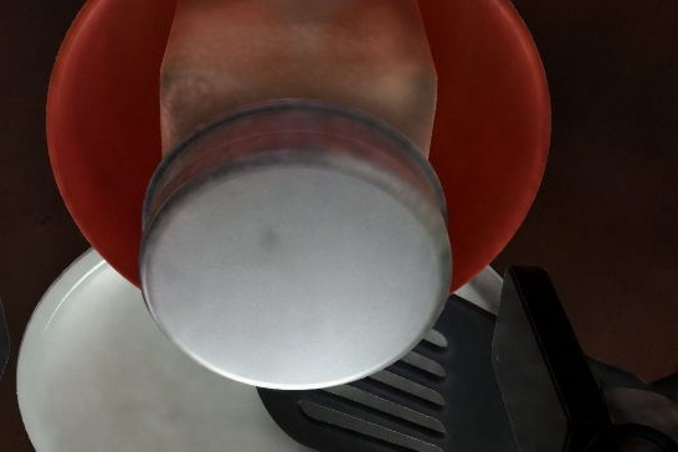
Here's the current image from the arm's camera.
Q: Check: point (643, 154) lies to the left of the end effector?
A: No
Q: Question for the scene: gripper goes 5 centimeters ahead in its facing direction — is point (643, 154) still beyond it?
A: Yes
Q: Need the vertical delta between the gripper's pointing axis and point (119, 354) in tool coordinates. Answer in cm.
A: 8.1 down
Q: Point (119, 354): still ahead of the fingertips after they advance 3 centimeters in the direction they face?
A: Yes
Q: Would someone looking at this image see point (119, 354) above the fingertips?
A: No
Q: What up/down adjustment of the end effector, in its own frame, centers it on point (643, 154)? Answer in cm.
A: 1.8 down
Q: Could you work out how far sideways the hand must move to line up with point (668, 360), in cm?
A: 12.4 to the right
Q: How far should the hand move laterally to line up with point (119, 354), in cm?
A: 4.1 to the left
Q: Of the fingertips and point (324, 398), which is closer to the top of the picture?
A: The fingertips
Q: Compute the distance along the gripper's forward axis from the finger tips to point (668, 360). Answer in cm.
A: 7.2
